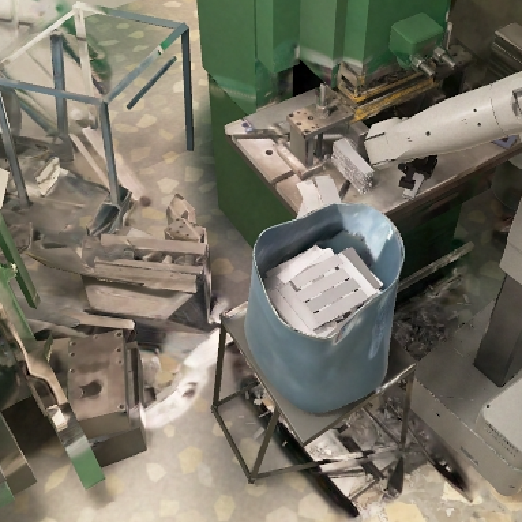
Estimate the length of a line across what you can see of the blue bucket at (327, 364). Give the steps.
Physical size ≈ 54.8 cm
Opposite edges: (309, 411), (334, 203)
Apparent size = √((334 - 309)² + (411 - 203)²) = 209 px
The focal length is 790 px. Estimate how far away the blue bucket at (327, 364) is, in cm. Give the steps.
Depth = focal length · physical size / apparent size = 790 · 54.8 / 209 = 207.1 cm
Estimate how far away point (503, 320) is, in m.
2.418
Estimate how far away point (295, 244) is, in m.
2.135
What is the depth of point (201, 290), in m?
2.864
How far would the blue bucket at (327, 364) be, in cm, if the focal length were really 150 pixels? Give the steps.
Depth = focal length · physical size / apparent size = 150 · 54.8 / 209 = 39.3 cm
